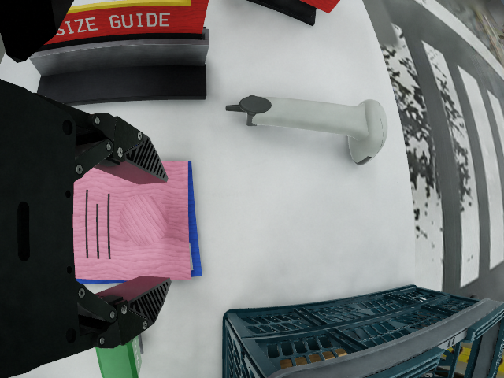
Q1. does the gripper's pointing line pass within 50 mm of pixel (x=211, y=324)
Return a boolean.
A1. False

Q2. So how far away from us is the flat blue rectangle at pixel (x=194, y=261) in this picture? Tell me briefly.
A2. Close to 245 mm.

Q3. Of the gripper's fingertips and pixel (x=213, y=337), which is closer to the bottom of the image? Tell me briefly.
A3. Pixel (x=213, y=337) is closer to the bottom edge than the gripper's fingertips.

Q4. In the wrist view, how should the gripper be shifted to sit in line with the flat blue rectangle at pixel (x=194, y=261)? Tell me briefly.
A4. Approximately 14 mm to the right and 32 mm down.

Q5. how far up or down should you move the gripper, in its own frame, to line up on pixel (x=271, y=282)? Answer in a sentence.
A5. The TCP, moving up or down in the gripper's frame to center on pixel (x=271, y=282), needs to go 59 mm down.

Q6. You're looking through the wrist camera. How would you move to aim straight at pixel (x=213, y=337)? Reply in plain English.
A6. 30 mm to the right and 119 mm down to line up with pixel (x=213, y=337).

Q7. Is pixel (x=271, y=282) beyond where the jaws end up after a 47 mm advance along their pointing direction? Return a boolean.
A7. True

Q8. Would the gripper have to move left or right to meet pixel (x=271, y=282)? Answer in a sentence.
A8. For pixel (x=271, y=282), it's right.

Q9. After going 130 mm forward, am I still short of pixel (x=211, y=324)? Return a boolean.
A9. False

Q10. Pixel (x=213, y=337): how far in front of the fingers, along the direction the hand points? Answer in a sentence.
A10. Pixel (x=213, y=337) is 61 mm ahead.

